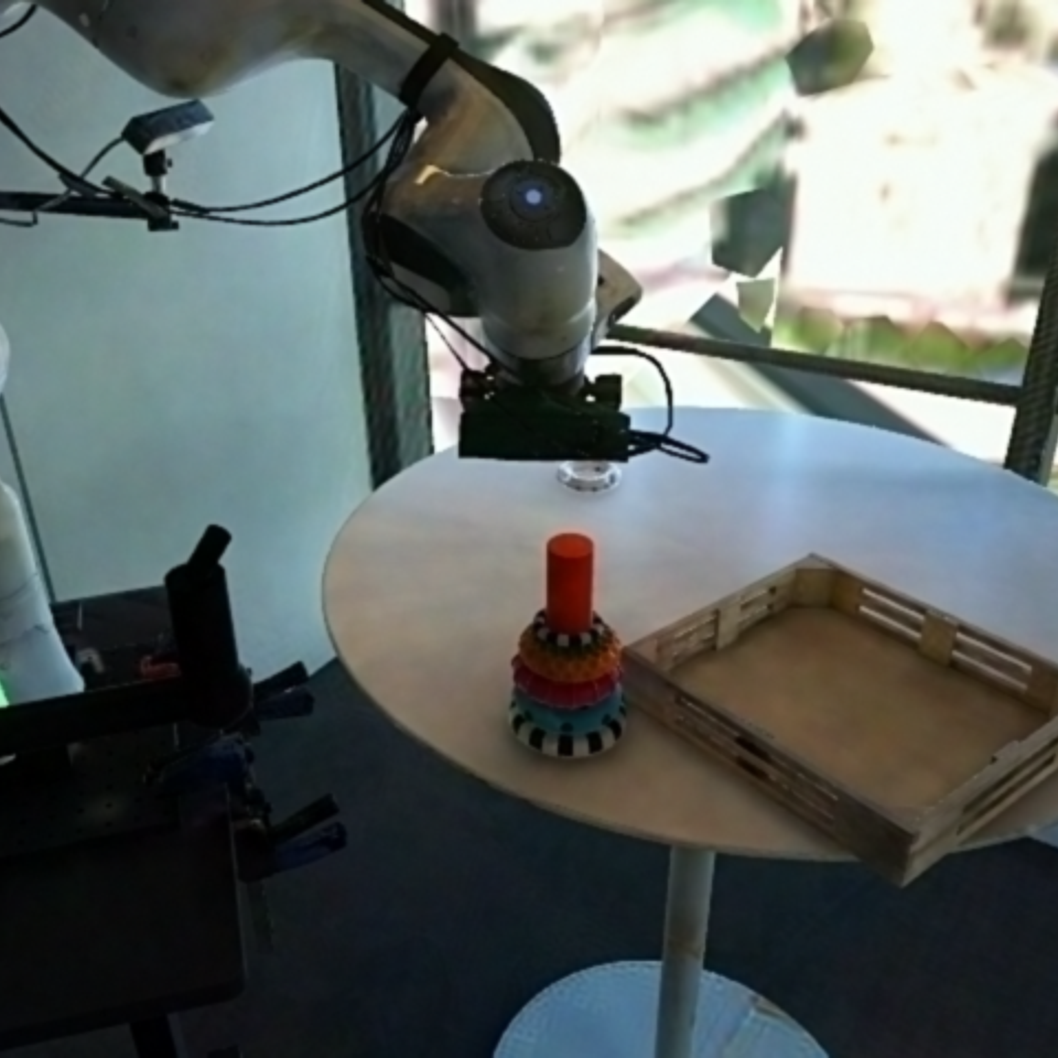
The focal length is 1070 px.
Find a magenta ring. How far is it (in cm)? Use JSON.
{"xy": [538, 686], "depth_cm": 92.2}
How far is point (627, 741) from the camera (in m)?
0.962
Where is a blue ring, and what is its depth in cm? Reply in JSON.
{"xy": [598, 719], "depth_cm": 92.7}
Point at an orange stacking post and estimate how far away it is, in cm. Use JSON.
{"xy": [565, 594], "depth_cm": 89.5}
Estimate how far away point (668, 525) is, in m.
1.304
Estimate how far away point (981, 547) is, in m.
1.217
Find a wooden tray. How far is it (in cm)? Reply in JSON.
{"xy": [915, 790], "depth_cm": 88.2}
